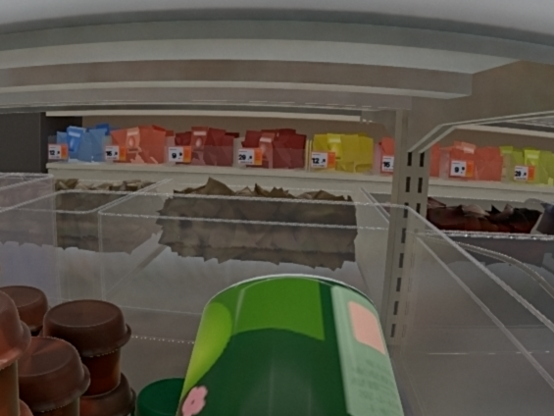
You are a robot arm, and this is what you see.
- the spot at pixel (x=337, y=325) distance to camera (centimeters): 9
- the spot at pixel (x=39, y=338)/the spot at pixel (x=326, y=405) closer to camera: spot at pixel (x=326, y=405)
- sensor-to-spot at pixel (x=46, y=110) distance (centimeters): 85
- nearer item, the spot at pixel (x=476, y=69) vs the spot at pixel (x=377, y=369): spot at pixel (x=377, y=369)
- the spot at pixel (x=347, y=17) camera range (centimeters): 9
